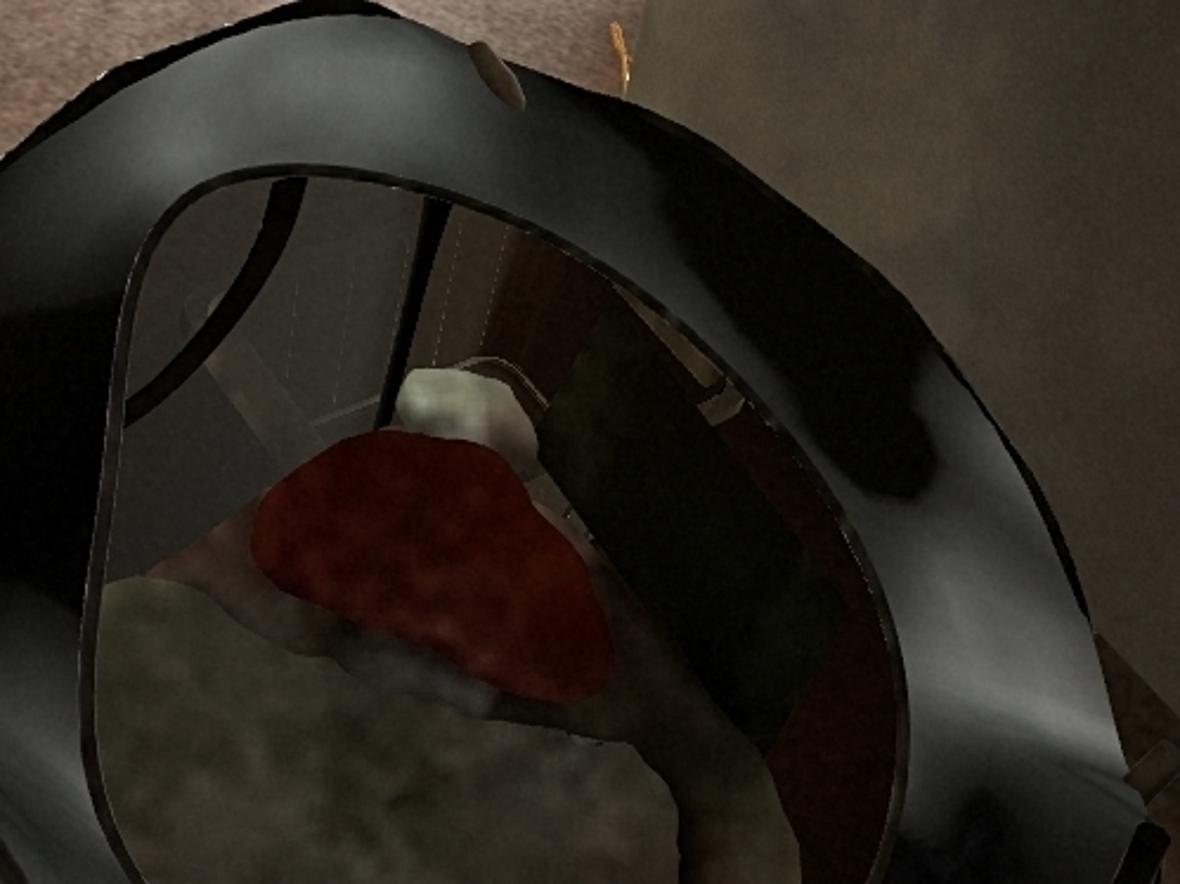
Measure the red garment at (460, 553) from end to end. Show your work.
Actual size ≈ 12.6 cm
Edges: (287, 475), (604, 618)
Size in the image = √((604 − 287)² + (618 − 475)²) = 348 px
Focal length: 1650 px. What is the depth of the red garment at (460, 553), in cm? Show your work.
Distance from the camera = focal length × actual size / size in the image = 1650 × 12.6 / 348 = 59.7 cm
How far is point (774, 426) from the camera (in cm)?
49.2
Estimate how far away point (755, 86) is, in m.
1.088
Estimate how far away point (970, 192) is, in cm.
96.2
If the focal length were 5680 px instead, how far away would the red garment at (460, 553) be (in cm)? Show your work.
Distance from the camera = focal length × actual size / size in the image = 5680 × 12.6 / 348 = 205.7 cm
